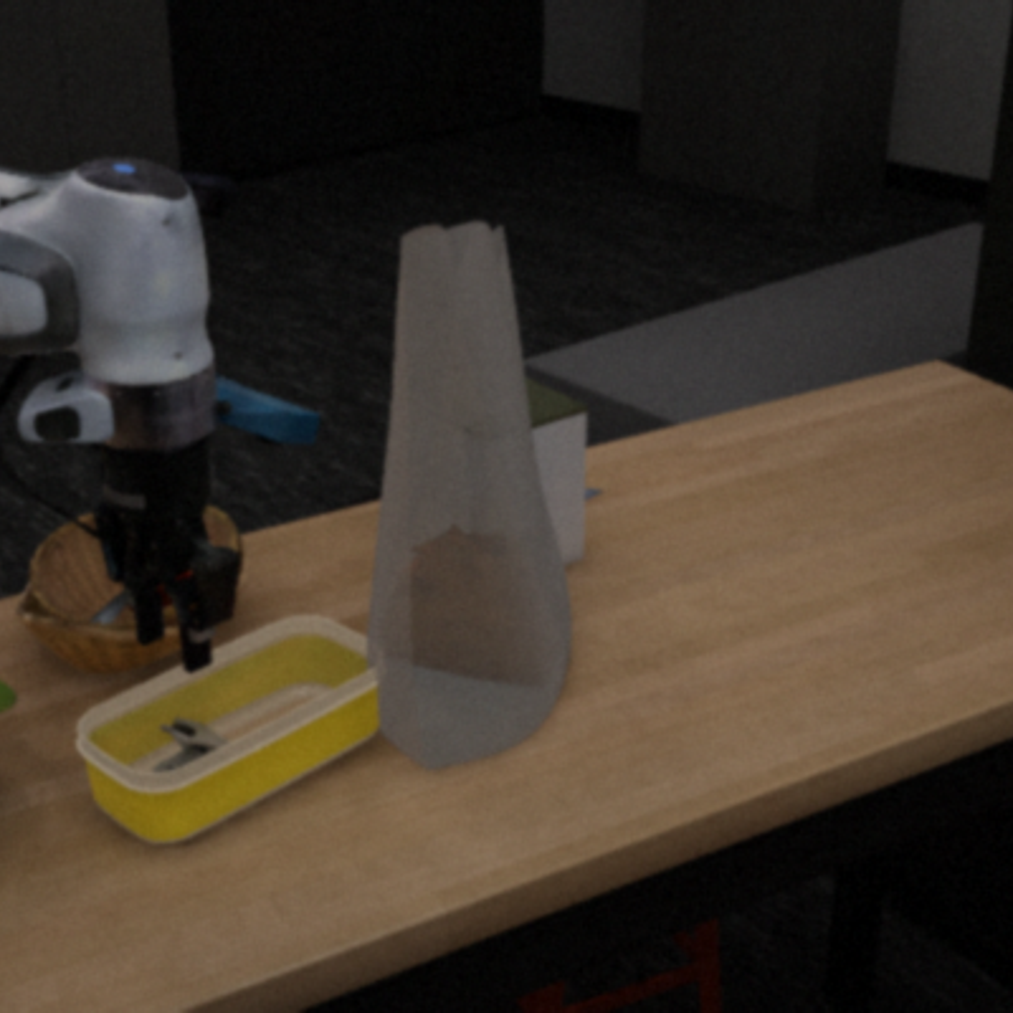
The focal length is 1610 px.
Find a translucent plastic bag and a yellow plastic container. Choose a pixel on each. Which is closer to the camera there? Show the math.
Translucent plastic bag: pixel (469, 669), depth ≈ 119.6 cm
Yellow plastic container: pixel (302, 692), depth ≈ 133.2 cm
Depths: 119.6 < 133.2
Answer: translucent plastic bag
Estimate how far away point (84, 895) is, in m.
1.113
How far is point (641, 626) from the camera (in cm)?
141.3
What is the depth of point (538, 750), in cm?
124.9
